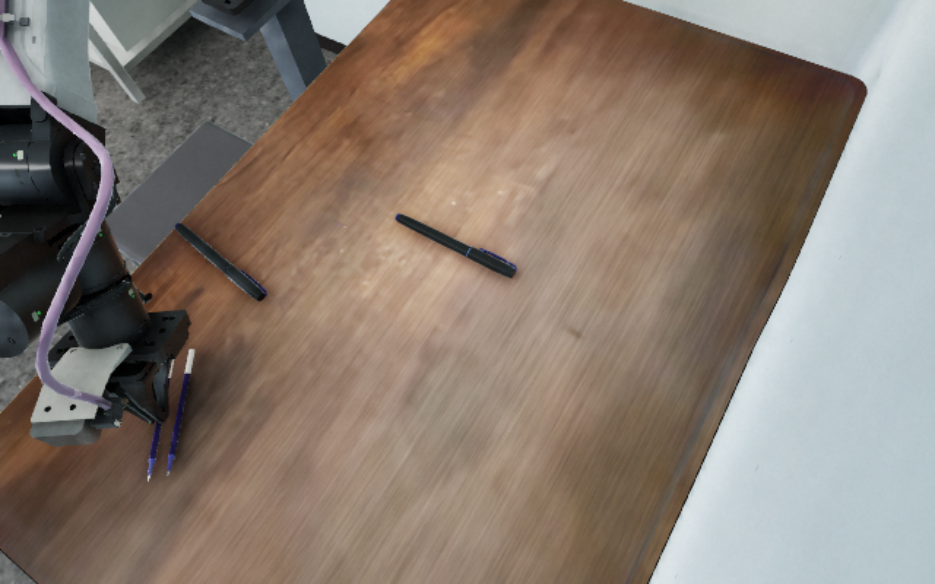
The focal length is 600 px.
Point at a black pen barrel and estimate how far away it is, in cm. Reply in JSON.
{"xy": [460, 248], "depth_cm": 64.0}
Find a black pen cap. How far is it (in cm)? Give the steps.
Location: (488, 263)
Edge pixels: (469, 250), (515, 273)
Size in pixels = √((515 − 469)² + (273 − 250)²) = 51 px
Physical size ≈ 5.5 cm
Distance from the camera = focal length × physical size / size in pixels = 600 × 5.5 / 51 = 64.7 cm
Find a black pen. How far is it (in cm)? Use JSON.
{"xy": [190, 237], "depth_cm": 67.2}
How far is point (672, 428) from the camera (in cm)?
55.1
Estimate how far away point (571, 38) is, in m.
0.79
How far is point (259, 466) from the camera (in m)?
0.56
